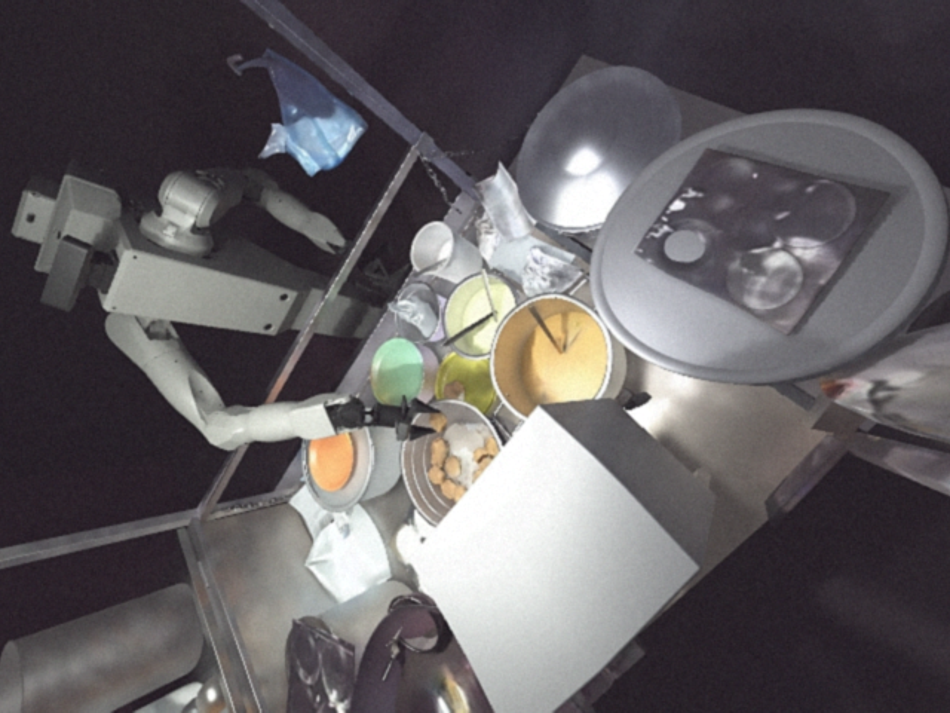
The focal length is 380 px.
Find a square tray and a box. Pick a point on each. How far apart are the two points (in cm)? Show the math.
Square tray: pixel (717, 183), depth: about 75.4 cm
Box: pixel (555, 505), depth: about 48.6 cm
Gap across the image: about 64.0 cm
Depth gap = 75.4 - 48.6 = 26.8 cm
Total distance = sqrt(gap across the image^2 + depth gap^2) = sqrt(64.0^2 + 26.8^2) = 69.4 cm
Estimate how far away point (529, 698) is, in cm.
47.1
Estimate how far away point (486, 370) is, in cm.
129.1
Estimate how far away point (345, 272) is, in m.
1.17
